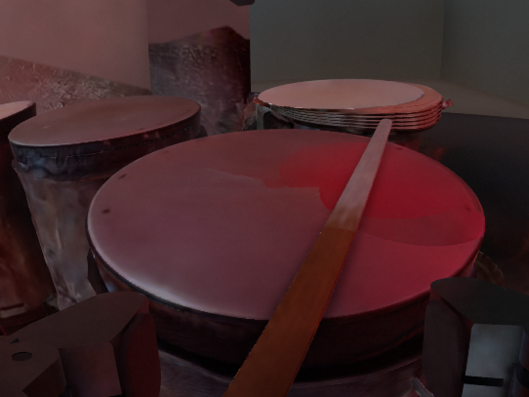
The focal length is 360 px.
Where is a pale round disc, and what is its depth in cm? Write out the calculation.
Pixel: (312, 97)
Opposite edges: (259, 94), (424, 94)
Span in pixels = 424 - 259 = 165 px
True span ≈ 38.2 cm
Distance = focal length × true span / span in pixels = 360 × 38.2 / 165 = 83.3 cm
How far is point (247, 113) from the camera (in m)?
1.068
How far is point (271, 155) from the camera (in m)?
0.430
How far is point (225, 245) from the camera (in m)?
0.255
